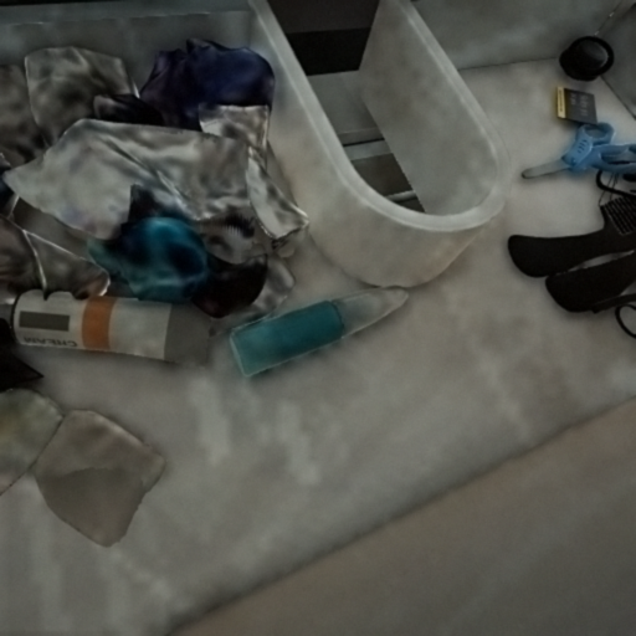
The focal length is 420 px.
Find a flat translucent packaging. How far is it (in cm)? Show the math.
Pixel: (103, 481)
Opposite edges: (46, 446), (140, 503)
Size in pixels = √((140 − 46)² + (503 − 446)²) = 110 px
True size ≈ 5.6 cm
Distance from the camera = focal length × true size / size in pixels = 420 × 5.6 / 110 = 21.4 cm
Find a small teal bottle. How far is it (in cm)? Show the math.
Pixel: (303, 332)
Opposite edges: (313, 303), (329, 344)
Size in pixels = √((329 − 313)² + (344 − 303)²) = 44 px
True size ≈ 2.7 cm
Distance from the camera = focal length × true size / size in pixels = 420 × 2.7 / 44 = 25.8 cm
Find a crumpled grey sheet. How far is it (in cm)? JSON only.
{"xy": [175, 167], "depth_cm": 20.7}
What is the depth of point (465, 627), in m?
0.094
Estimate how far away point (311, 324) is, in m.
0.239
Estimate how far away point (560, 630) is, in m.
0.079
